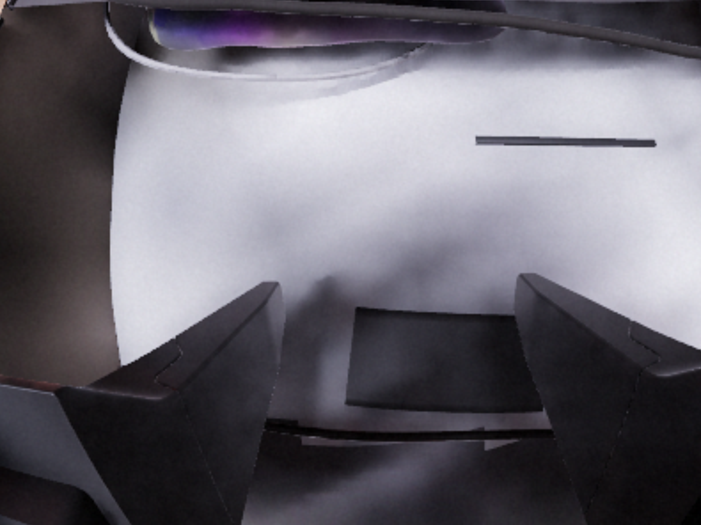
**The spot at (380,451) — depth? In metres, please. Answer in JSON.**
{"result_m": 0.134}

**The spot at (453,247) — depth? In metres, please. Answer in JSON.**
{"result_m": 0.149}

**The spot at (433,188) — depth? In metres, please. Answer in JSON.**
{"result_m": 0.155}

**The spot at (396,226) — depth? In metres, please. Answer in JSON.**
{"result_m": 0.152}

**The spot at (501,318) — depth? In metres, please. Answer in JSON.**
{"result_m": 0.139}

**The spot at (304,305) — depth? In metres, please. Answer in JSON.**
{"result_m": 0.150}

